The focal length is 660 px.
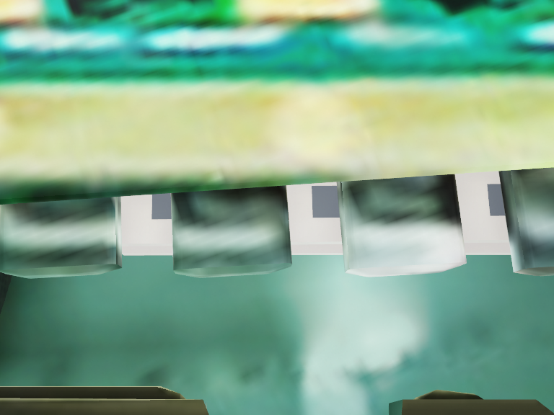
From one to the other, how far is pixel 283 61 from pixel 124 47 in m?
0.020

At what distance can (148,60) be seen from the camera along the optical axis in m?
0.083

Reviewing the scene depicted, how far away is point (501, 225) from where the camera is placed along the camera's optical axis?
0.299ft

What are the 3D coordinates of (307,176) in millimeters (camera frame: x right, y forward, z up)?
(4, 81, 4)

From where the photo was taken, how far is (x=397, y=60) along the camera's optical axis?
0.085 meters

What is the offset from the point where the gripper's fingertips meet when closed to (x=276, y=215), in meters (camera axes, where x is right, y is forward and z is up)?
(-0.002, -0.020, 0.006)

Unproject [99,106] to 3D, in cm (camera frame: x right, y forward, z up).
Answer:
(-2.2, 8.2, 1.3)

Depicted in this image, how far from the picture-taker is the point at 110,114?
0.267ft

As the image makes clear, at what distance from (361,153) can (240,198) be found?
0.63 inches

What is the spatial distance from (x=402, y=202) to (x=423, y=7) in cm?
2.6

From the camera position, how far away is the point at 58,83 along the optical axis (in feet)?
0.269

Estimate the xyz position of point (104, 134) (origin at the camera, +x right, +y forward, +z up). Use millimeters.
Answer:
(-21, 81, 9)

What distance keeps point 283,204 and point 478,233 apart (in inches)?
1.10

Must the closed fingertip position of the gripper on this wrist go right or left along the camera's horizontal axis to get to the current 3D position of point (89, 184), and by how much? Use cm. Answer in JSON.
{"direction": "left", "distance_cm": 2.5}

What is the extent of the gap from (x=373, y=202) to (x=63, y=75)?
43 millimetres

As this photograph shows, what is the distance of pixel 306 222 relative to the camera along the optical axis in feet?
0.296

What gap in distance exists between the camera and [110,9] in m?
0.085

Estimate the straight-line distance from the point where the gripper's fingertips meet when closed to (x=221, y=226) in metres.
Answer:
0.023

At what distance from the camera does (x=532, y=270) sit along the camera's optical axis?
0.275ft

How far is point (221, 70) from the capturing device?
3.28 inches
